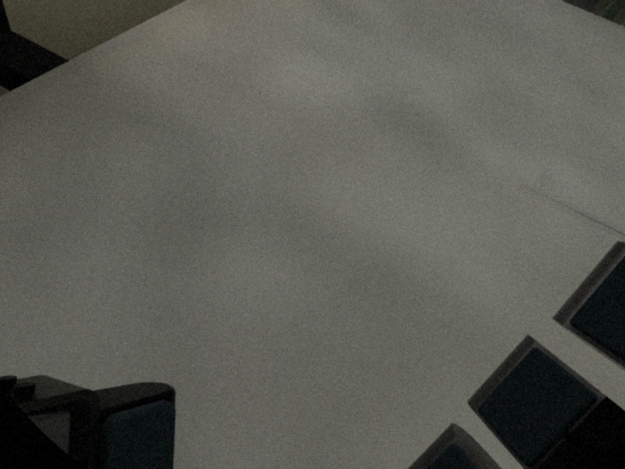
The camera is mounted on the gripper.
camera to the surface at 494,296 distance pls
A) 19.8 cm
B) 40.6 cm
B)
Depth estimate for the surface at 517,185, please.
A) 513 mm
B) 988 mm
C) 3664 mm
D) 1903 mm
A)
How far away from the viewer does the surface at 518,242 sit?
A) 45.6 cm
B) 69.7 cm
A)
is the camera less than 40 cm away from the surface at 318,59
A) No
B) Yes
A)
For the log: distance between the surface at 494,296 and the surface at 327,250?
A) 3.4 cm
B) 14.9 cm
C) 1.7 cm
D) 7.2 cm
B)
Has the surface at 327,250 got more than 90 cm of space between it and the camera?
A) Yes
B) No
B)
